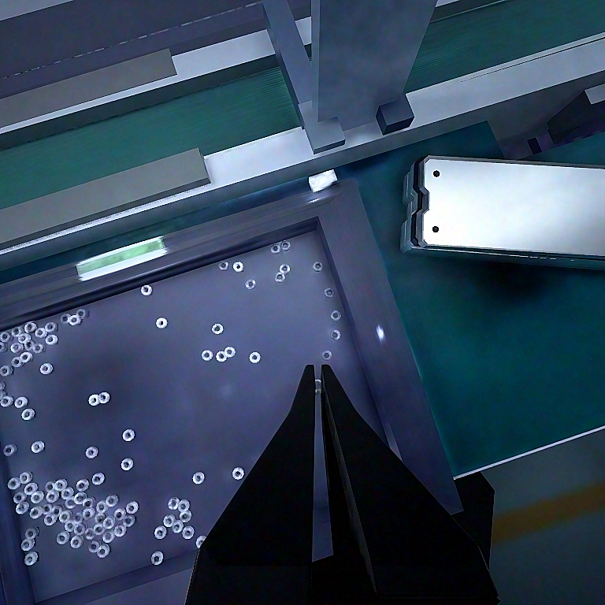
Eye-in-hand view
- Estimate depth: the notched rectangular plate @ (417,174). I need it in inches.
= 6.3
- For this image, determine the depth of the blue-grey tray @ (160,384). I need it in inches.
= 6.6
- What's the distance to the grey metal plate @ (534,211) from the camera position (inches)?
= 6.0
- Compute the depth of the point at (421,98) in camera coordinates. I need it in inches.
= 6.8
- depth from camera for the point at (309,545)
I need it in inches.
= 1.9
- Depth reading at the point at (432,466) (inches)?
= 6.1
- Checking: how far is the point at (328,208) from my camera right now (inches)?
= 6.7
